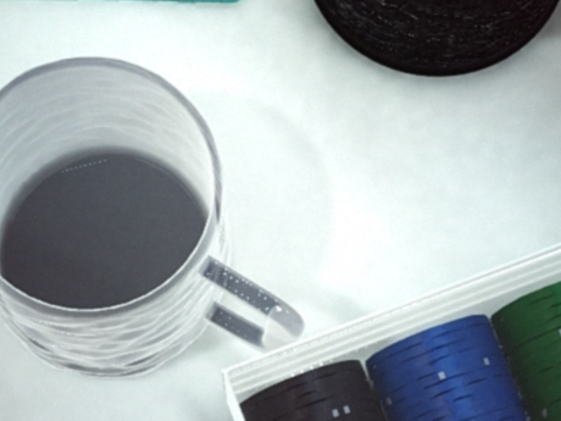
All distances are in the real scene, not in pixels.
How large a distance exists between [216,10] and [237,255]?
78 mm

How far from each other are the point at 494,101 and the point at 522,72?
13mm

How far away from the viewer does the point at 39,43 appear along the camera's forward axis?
88.7 cm

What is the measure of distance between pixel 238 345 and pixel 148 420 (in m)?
0.035

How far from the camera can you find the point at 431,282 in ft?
2.854

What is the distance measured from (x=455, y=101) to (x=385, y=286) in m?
0.062

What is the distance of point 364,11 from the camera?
84.9 cm

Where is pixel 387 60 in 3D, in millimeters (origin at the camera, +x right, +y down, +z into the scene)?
(33, -46, 880)

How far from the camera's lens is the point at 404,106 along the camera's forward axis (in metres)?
0.883

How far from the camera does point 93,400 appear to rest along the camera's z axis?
86.2 cm

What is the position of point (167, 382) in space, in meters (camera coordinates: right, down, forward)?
(-0.034, 0.052, 0.863)

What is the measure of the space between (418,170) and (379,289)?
0.039 metres

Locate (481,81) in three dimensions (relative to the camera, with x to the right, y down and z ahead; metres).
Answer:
(0.062, -0.040, 0.884)

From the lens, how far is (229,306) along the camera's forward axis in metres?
0.868

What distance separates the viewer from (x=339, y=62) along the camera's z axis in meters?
0.886

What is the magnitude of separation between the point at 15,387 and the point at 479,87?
0.170 m

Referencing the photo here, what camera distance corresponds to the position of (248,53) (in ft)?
2.908

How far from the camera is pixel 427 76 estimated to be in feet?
2.891
